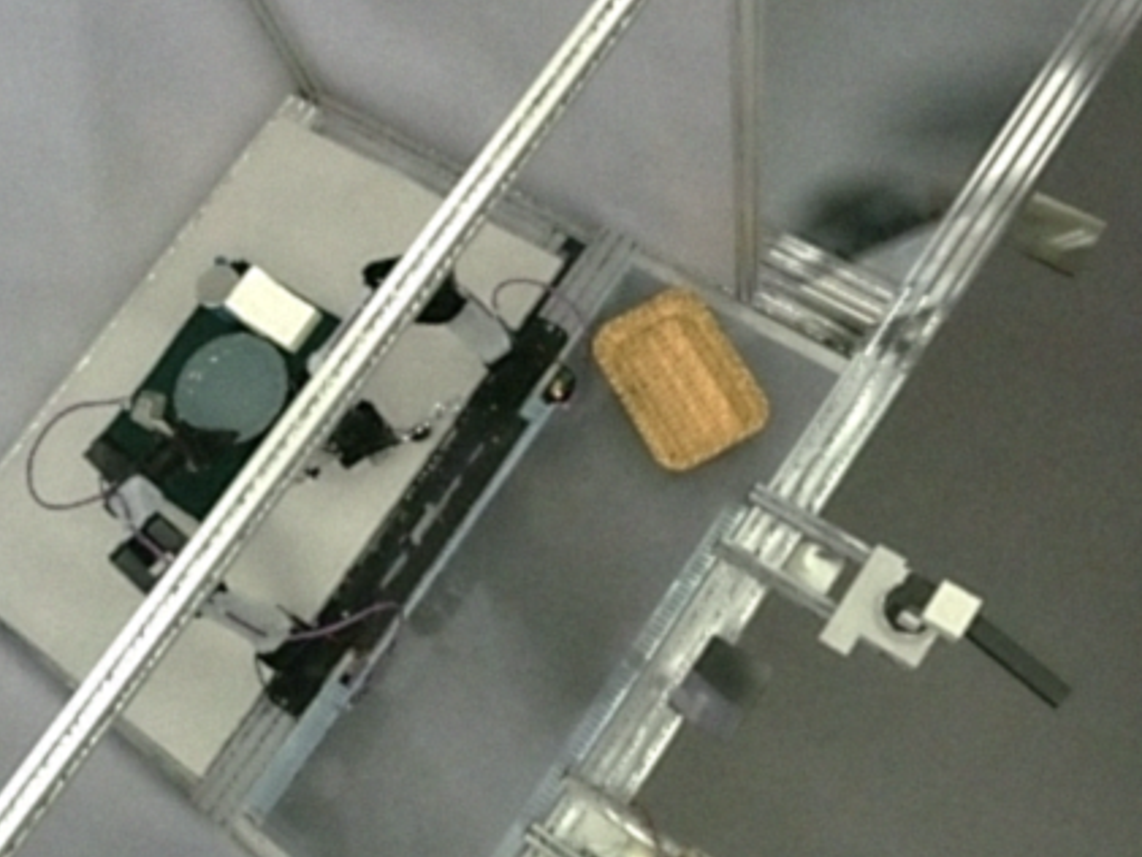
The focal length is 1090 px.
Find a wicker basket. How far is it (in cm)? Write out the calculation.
Position in the image: (693, 362)
Edge pixels: (626, 410), (732, 347)
Span in pixels = √((732 − 626)² + (410 − 347)²) = 123 px
Physical span ≈ 20.5 cm
Depth = focal length × physical span ÷ span in pixels = 1090 × 20.5 ÷ 123 = 181.7 cm
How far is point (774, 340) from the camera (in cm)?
186.4
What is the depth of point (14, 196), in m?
1.838
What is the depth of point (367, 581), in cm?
187.6
